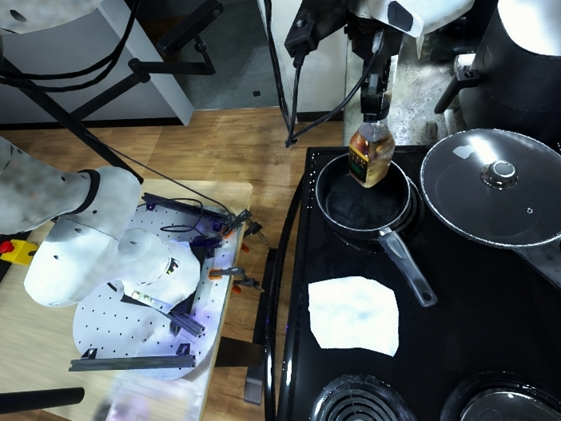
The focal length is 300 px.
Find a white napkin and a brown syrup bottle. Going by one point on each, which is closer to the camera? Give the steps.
White napkin: at (344, 319), depth ≈ 60.2 cm
Brown syrup bottle: at (375, 156), depth ≈ 52.3 cm
Comparison: 52.3 < 60.2
Closer to the camera: brown syrup bottle
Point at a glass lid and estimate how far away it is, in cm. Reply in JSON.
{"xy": [516, 207], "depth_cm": 54.9}
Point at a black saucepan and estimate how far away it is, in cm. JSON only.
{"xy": [366, 214], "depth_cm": 69.4}
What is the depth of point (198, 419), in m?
0.66
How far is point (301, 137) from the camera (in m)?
2.05
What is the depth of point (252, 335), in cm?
146.9
